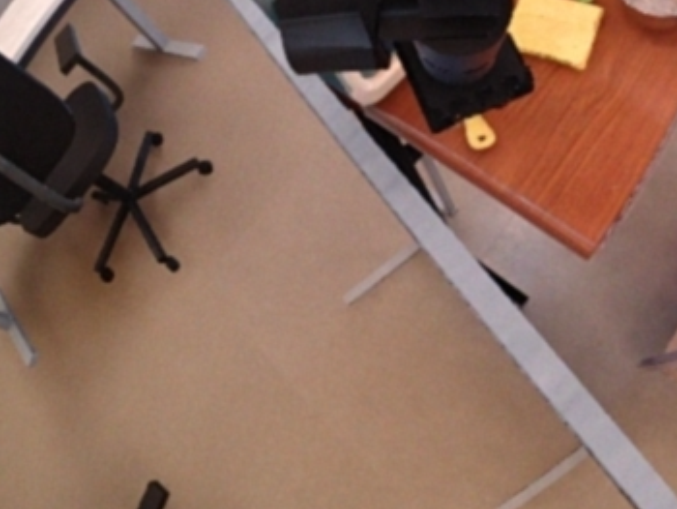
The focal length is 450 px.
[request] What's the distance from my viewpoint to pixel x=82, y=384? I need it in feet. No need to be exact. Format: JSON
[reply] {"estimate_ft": 5}
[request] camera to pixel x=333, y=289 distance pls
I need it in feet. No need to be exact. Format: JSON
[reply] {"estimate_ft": 4}
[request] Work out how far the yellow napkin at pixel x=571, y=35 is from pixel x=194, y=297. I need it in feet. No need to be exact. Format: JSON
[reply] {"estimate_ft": 4}
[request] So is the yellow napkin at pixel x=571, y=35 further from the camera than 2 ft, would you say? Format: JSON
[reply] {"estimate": false}
